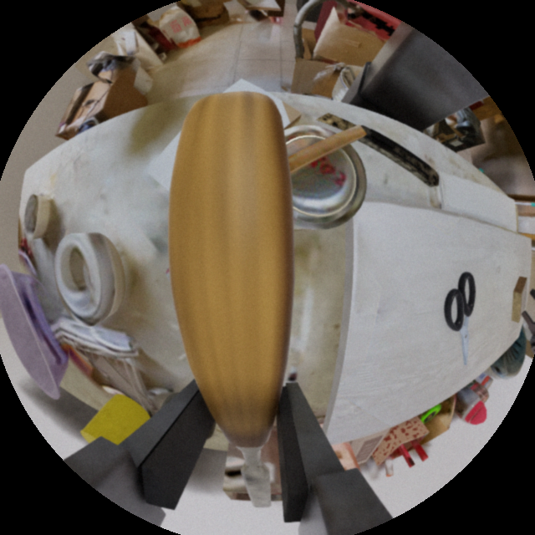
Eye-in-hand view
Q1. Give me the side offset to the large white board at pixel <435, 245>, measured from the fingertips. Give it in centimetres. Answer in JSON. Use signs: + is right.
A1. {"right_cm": 19.5}

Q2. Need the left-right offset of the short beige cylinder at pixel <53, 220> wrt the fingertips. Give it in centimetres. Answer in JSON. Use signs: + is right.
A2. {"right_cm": -35.4}

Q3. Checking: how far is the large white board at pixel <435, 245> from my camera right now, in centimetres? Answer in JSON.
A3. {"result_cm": 15.9}

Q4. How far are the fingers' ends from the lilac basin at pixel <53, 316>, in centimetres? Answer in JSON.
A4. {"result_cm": 40.4}

